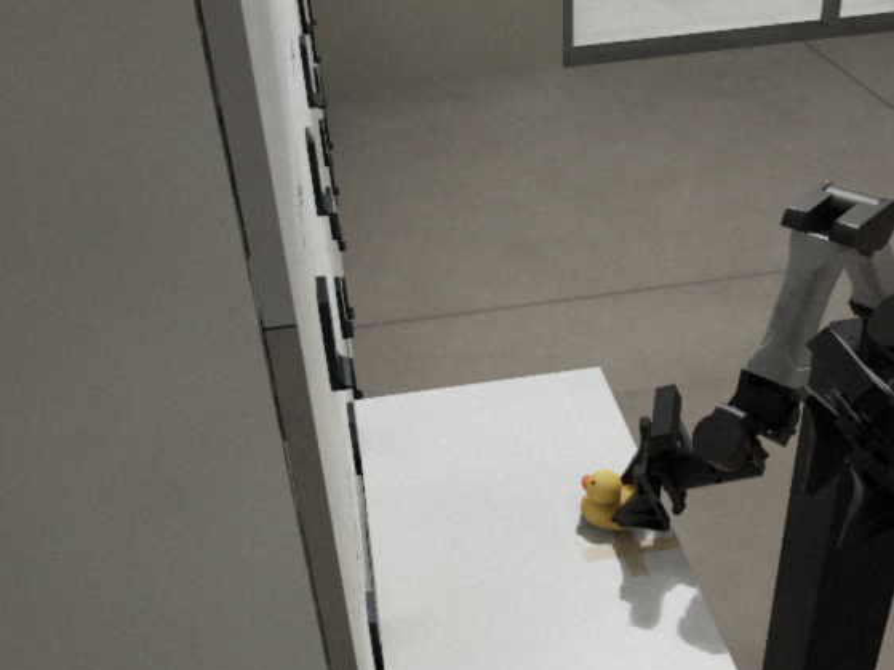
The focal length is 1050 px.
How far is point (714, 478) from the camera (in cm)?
128.3
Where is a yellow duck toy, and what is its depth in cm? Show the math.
Pixel: (598, 494)
Opposite edges: (607, 470), (607, 529)
Size in the image = 529 - 470 = 59 px
Physical size ≈ 7.8 cm
Depth = focal length × physical size / size in the image = 1050 × 7.8 / 59 = 138.8 cm
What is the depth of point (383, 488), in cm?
147.5
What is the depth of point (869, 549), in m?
1.695
